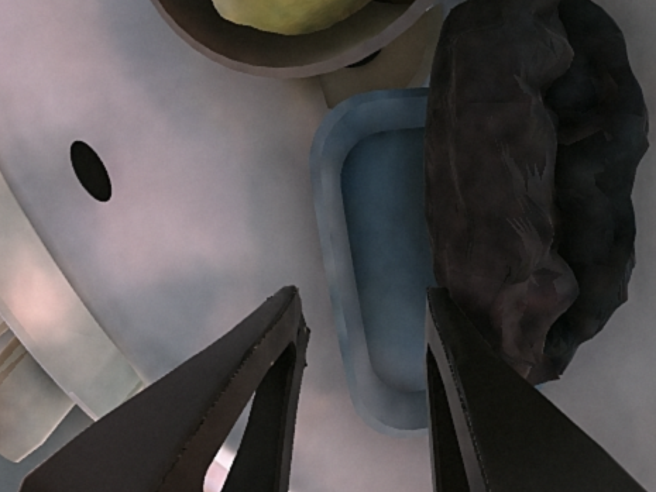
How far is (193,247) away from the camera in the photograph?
0.152 meters

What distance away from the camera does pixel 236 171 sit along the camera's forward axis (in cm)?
15.7

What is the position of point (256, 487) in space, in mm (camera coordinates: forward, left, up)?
(75, 18, -53)

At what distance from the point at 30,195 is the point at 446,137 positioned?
148 millimetres

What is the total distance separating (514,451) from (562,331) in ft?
0.207

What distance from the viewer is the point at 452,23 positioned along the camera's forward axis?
0.087 m

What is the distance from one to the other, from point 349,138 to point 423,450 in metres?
0.132

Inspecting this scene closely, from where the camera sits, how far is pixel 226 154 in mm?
155

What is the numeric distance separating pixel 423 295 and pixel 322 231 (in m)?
0.045

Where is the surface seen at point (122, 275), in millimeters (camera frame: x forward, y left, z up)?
(141, 82, -12)

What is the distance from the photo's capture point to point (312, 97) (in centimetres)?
15.8

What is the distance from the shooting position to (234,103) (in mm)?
153

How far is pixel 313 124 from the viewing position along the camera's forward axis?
161 millimetres

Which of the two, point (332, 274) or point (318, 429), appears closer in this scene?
point (332, 274)

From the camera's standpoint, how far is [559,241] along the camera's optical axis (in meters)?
0.083

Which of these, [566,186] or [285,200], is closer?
[566,186]

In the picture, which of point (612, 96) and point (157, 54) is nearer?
point (612, 96)

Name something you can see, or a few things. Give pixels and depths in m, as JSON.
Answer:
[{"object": "hot water faucet handle", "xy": [17, 398], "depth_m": 0.119}, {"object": "black cloth", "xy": [517, 66], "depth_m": 0.064}]
